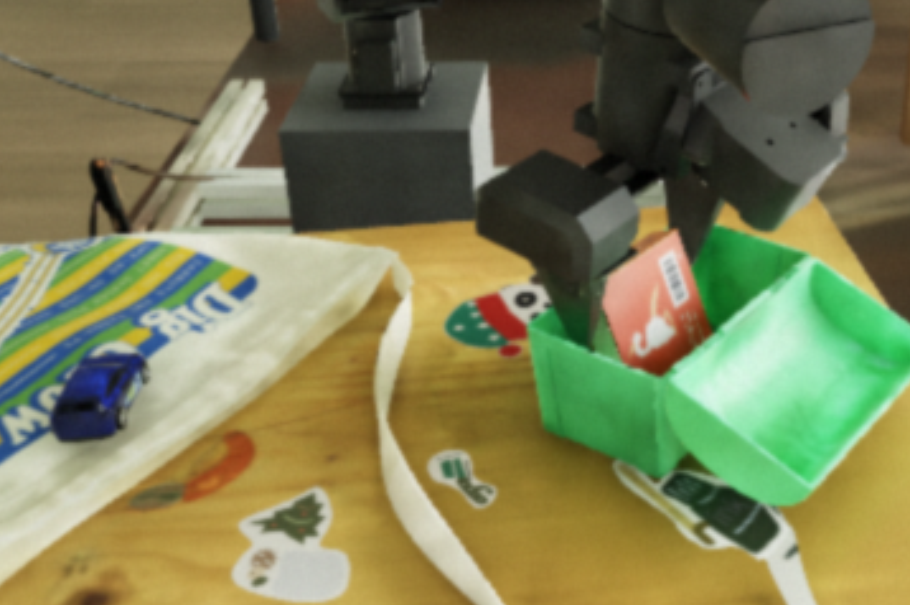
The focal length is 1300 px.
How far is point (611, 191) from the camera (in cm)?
53.8
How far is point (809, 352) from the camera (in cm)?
64.5
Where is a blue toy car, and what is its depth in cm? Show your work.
Pixel: (105, 397)
Edges: (66, 381), (129, 411)
Span in pixels = √((129 - 66)² + (411 - 381)²) = 70 px
Real span ≈ 3.2 cm
Distance from the camera = focal length × real span / span in pixels = 1300 × 3.2 / 70 = 59.4 cm
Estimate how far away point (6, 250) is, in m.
0.78
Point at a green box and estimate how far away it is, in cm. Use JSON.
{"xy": [832, 344], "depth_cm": 65.5}
